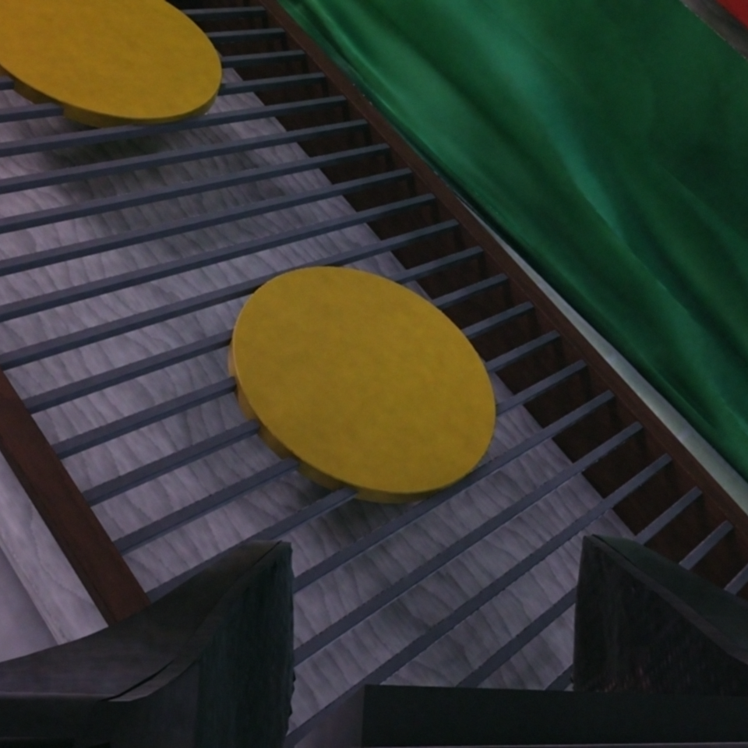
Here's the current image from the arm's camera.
Q1. Quick one: depth of the surface at column 278, row 416?
(a) 22cm
(b) 32cm
(c) 10cm
(d) 15cm
A1. a

Q2. Please report the distance between the fingertips and the surface at column 609, row 140.
(a) 19cm
(b) 31cm
(c) 11cm
A2. b

Q3. How far left or right should I steer the arm to line up with the surface at column 278, row 416?
(a) left by 3cm
(b) right by 3cm
A3. a

